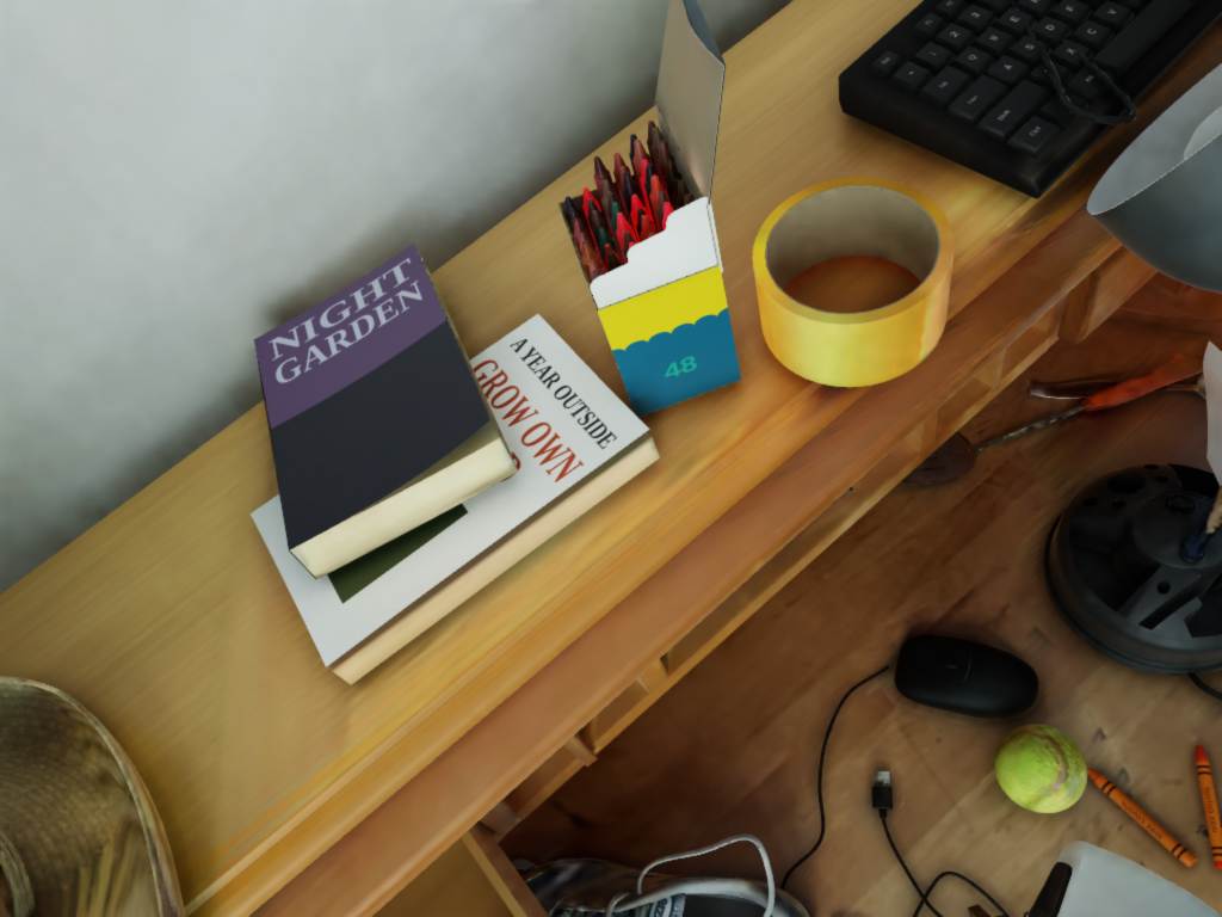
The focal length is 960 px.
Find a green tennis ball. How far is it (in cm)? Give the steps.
Pixel: (1035, 774)
Edges: (1040, 725), (1040, 813)
Size in pixels = 813 − 725 = 88 px
Actual size ≈ 6.2 cm
Distance = focal length × actual size / size in pixels = 960 × 6.2 / 88 = 67.6 cm
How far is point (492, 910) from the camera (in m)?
0.62
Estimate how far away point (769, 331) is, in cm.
47.0
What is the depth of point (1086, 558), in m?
0.81
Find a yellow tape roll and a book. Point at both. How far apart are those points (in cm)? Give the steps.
Yellow tape roll: pixel (844, 340), depth ≈ 43.4 cm
Book: pixel (402, 455), depth ≈ 43.8 cm
Difference in the image plane ≈ 20.6 cm
Depth difference = 43.8 − 43.4 = 0.4 cm
Straight-line distance = √(difference in the image plane² + depth difference²) = √(20.6² + 0.4²) = 20.6 cm
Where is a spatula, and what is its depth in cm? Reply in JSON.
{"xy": [957, 455], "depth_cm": 88.8}
